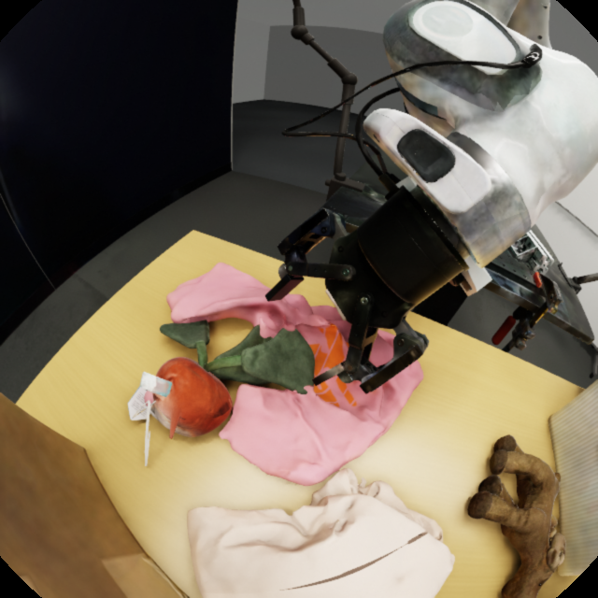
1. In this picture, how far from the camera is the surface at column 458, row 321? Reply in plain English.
Its depth is about 144.2 cm.
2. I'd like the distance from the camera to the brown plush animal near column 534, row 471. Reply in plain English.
I'd estimate 18.5 cm.
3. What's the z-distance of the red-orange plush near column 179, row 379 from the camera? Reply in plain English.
About 21.4 cm.
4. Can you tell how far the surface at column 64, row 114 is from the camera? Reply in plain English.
Estimated at 83.9 cm.
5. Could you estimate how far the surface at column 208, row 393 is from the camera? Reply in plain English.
22.0 cm from the camera.
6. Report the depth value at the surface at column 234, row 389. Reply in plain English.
Roughly 29.3 cm from the viewpoint.
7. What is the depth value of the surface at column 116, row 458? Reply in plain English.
The depth is 21.1 cm.
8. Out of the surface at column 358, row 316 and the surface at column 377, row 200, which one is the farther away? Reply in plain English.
The surface at column 377, row 200 is the farther one.
